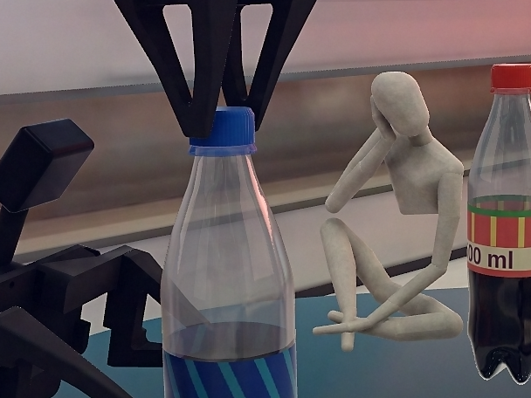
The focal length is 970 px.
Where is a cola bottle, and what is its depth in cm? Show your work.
Position in the image: (210, 259)
Endpoints: (162, 336), (295, 333)
Size in pixels = √((295 − 162)² + (336 − 333)²) = 133 px
Physical size ≈ 6.2 cm
Distance from the camera = focal length × physical size / size in pixels = 970 × 6.2 / 133 = 45.2 cm
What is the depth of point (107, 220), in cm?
207.1
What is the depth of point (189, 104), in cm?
43.3
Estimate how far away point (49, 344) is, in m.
0.438
